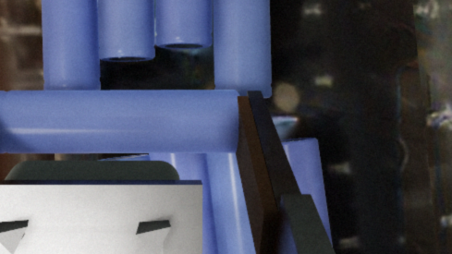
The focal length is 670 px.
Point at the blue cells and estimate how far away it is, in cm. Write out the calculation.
Position in the image: (123, 9)
Edge pixels: (98, 18), (154, 18)
Span in pixels = 154 - 98 = 56 px
True span ~ 1.8 cm
Distance = focal length * true span / span in pixels = 670 * 1.8 / 56 = 21.5 cm
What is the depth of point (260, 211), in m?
0.146
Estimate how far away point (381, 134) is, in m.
0.228
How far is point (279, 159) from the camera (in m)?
0.156
